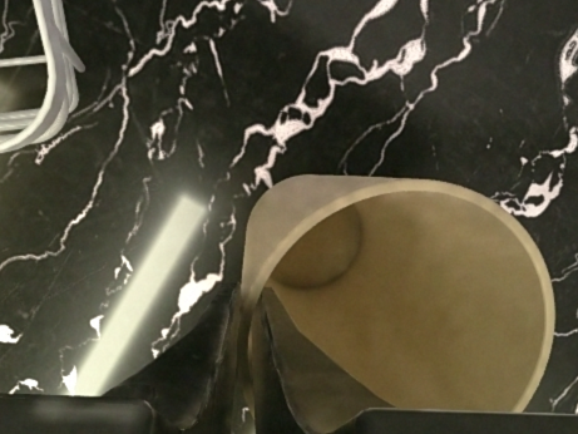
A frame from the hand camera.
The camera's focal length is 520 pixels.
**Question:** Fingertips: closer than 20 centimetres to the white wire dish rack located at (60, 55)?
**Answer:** yes

